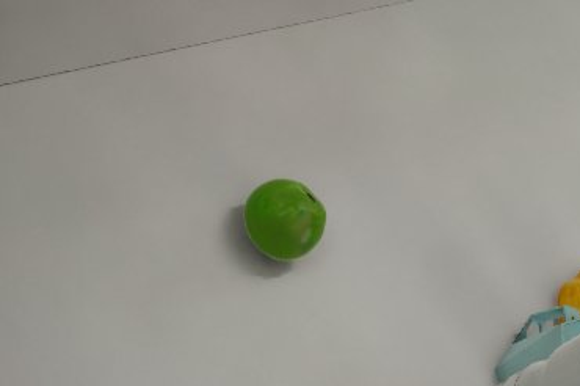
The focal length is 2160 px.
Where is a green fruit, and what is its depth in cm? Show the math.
Pixel: (284, 228)
Opposite edges: (254, 189), (313, 248)
Size in pixels = √((313 - 254)² + (248 - 189)²) = 83 px
Physical size ≈ 8.4 cm
Distance from the camera = focal length × physical size / size in pixels = 2160 × 8.4 / 83 = 218.6 cm
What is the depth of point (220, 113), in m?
2.27
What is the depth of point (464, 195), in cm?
244.7
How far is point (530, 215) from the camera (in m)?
2.50
